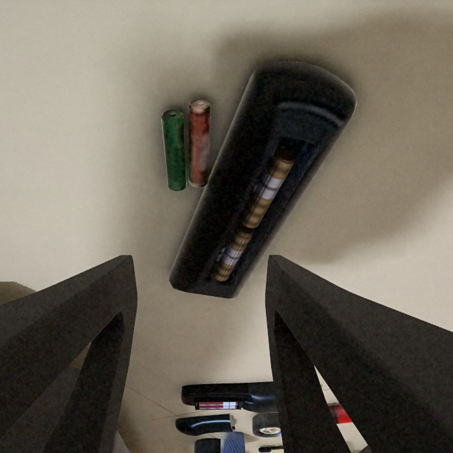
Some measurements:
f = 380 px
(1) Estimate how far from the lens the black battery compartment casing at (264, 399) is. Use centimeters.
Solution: 41.9cm.
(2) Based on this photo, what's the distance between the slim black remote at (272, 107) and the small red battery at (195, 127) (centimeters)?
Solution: 3.7cm.
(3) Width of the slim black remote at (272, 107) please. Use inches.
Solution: 1.9in.
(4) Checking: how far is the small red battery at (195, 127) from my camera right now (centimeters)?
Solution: 17.7cm.
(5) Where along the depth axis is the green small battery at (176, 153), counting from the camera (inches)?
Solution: 7.4in.
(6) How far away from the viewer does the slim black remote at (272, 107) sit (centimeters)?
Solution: 16.0cm.
